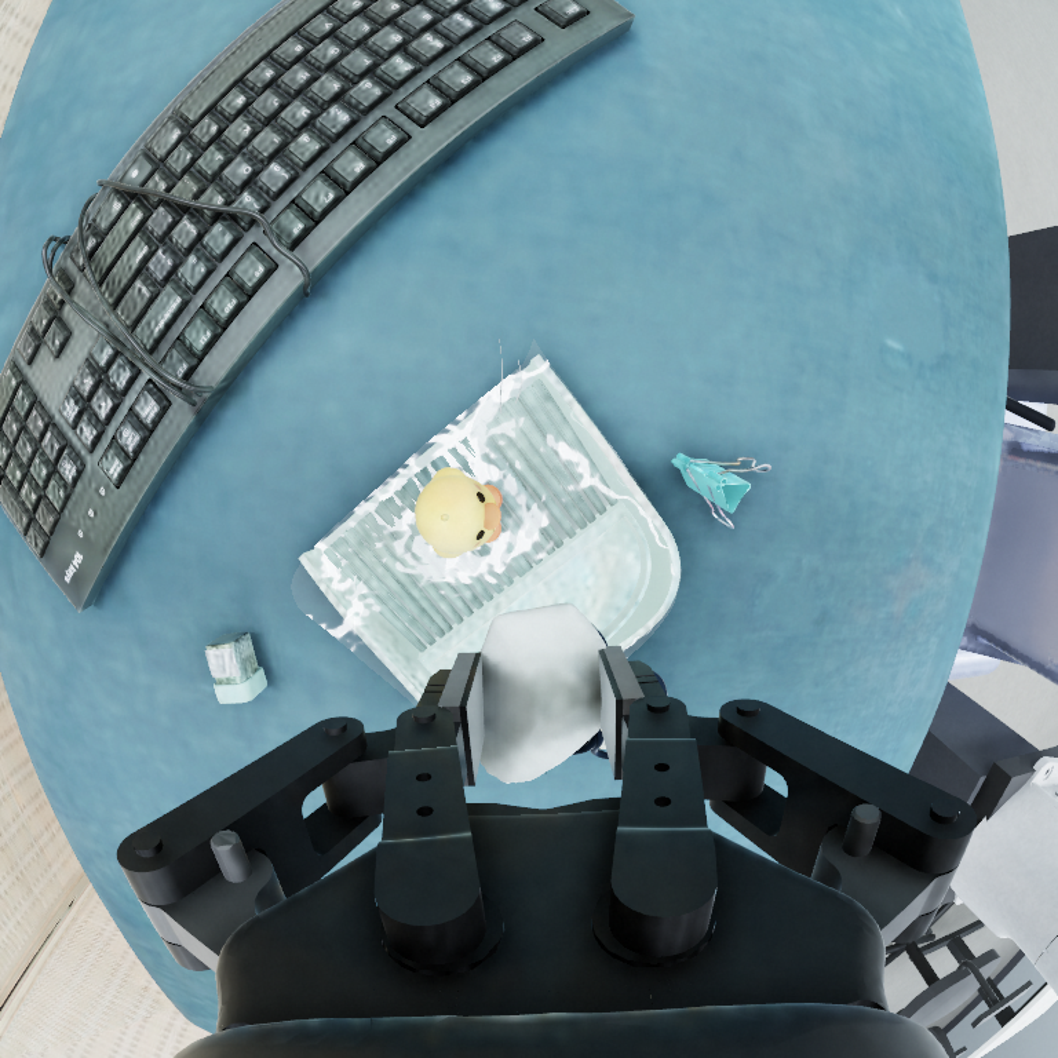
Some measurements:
Where along the depth axis is the black keyboard at (x=75, y=411), counting from the camera? Give it in metres. Round it.
0.21
i wonder if the yellow rubber duck at (x=442, y=507) is wider than 0.018 m
yes
